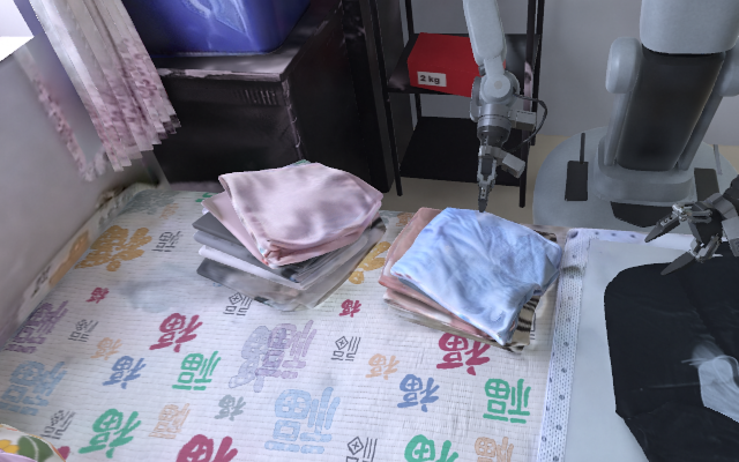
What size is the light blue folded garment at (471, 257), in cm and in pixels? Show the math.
Physical size ≈ 26.4 cm
Edge pixels: (423, 228), (532, 296)
Size in the image = √((532 - 423)² + (296 - 228)²) = 128 px
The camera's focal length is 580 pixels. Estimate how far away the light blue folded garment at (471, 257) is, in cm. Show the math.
Depth = focal length · physical size / size in the image = 580 · 26.4 / 128 = 119.6 cm
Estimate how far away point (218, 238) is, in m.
1.324
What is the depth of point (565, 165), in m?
1.735
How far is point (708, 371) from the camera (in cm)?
102.4
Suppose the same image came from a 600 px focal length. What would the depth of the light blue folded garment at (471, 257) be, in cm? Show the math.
Depth = focal length · physical size / size in the image = 600 · 26.4 / 128 = 123.8 cm
